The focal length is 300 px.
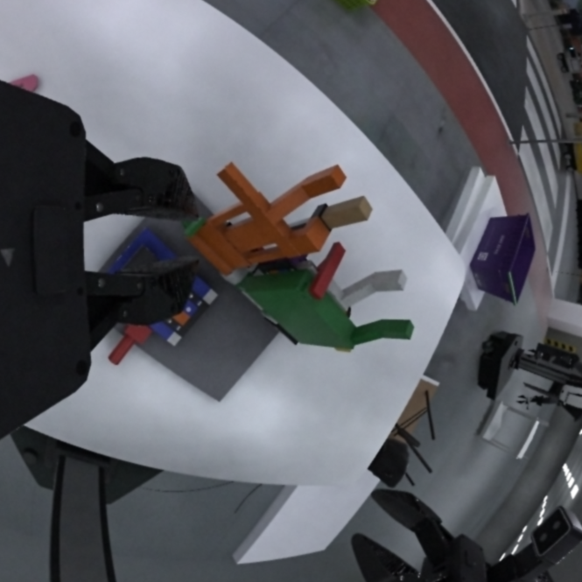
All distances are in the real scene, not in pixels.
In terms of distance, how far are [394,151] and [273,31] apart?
906mm

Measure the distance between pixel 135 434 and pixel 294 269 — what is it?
1.015 ft

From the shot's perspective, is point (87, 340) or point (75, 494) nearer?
point (87, 340)

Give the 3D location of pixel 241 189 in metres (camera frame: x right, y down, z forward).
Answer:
(-0.036, -0.073, 0.206)

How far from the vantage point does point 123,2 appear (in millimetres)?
205

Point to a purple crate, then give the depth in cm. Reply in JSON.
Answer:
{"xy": [499, 270], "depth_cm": 160.9}

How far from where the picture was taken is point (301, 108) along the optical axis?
0.36 meters

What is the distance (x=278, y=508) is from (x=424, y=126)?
2564 mm

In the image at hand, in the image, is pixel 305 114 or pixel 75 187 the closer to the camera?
pixel 75 187

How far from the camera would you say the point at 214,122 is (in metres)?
0.31

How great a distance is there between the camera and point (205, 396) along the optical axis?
0.38m

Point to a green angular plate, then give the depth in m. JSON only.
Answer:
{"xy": [318, 320], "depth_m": 0.271}

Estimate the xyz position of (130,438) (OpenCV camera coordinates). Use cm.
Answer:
(-21.7, 19.9, 33.4)

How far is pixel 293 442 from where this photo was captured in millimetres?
478

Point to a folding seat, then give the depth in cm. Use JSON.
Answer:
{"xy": [393, 452], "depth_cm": 146.5}

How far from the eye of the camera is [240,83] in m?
0.31

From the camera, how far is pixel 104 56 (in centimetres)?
22.3

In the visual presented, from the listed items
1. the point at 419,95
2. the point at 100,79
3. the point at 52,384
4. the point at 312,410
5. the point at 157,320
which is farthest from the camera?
the point at 419,95

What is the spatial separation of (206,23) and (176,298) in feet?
1.20

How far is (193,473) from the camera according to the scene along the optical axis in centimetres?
39.2
